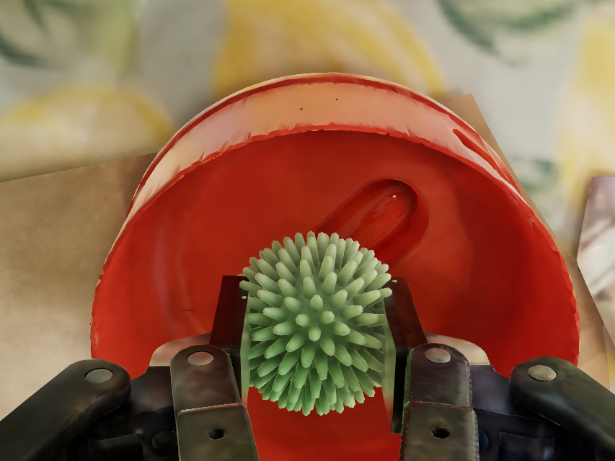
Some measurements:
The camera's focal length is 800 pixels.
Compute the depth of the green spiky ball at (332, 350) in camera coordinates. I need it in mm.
The green spiky ball at (332, 350) has a depth from the camera of 174 mm.

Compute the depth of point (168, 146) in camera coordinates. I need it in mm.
Point (168, 146) has a depth from the camera of 218 mm.

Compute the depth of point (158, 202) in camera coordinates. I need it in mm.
Point (158, 202) has a depth from the camera of 231 mm.

